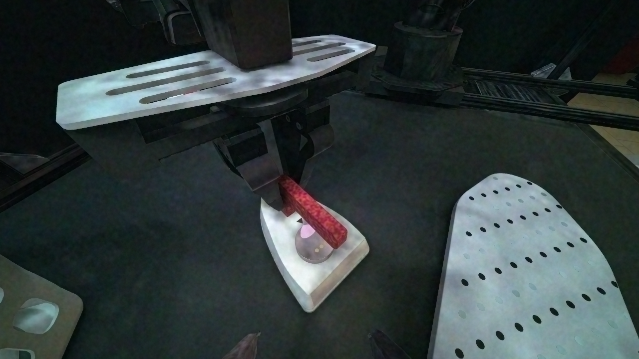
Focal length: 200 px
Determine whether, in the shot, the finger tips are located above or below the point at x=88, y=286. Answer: In the shot, the finger tips are below the point at x=88, y=286.
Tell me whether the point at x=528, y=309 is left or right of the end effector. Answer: Should be right.
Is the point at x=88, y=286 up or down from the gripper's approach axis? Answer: Move the gripper down.
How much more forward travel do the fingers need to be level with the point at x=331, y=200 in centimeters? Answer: About 14.3 cm along the axis.
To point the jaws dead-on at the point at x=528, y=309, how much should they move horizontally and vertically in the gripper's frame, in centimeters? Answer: Move the gripper 14.8 cm to the right and 2.0 cm down.
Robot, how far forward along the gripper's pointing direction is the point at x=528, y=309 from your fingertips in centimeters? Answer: The point at x=528, y=309: 3.4 cm.
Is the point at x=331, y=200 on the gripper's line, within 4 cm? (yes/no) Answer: Yes.
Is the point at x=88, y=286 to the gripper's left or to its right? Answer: The point at x=88, y=286? left.
